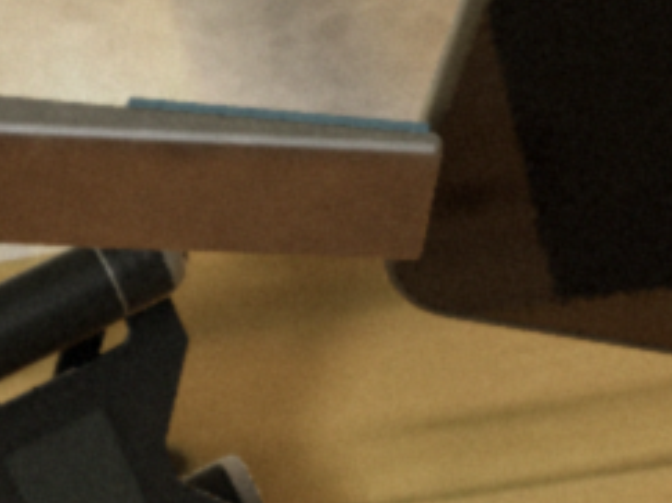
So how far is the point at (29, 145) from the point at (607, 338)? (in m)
Roughly 0.126 m
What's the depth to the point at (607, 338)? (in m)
Roughly 0.490 m
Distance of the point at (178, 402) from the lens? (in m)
Roughly 0.858 m
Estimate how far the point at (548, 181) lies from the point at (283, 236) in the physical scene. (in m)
Roughly 0.062 m
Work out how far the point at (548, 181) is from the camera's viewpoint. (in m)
Roughly 0.465 m
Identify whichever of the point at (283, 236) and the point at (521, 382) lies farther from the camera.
The point at (521, 382)
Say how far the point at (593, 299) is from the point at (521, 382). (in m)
Roughly 0.353 m
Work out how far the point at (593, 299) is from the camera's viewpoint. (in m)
Roughly 0.484 m
